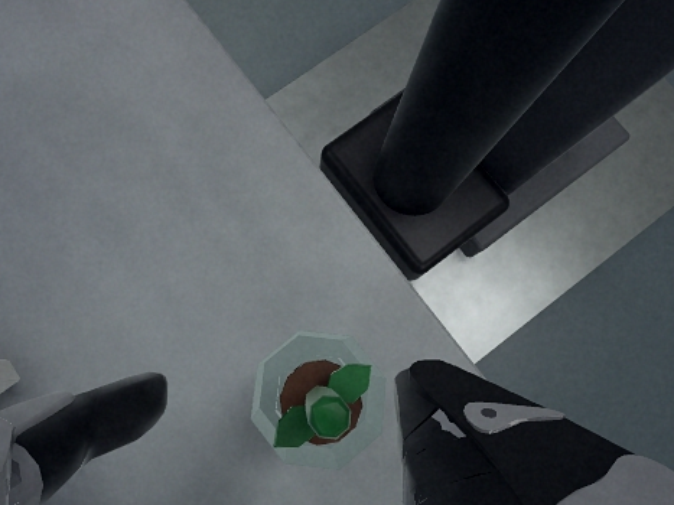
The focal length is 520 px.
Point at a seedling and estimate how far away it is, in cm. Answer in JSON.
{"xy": [324, 411], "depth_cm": 12.4}
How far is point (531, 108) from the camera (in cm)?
68.9
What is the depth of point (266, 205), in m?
0.24
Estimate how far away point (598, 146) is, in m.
0.93
